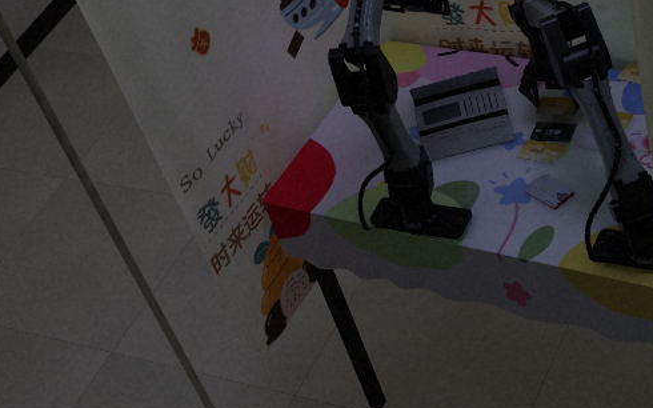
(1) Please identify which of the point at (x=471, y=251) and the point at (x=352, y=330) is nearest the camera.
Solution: The point at (x=471, y=251).
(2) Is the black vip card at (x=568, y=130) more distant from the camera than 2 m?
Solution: Yep.
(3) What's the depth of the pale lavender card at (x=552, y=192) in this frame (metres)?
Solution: 2.59 m.
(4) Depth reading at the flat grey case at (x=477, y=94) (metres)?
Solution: 2.87 m.
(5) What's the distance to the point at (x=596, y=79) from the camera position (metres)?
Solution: 2.32 m.
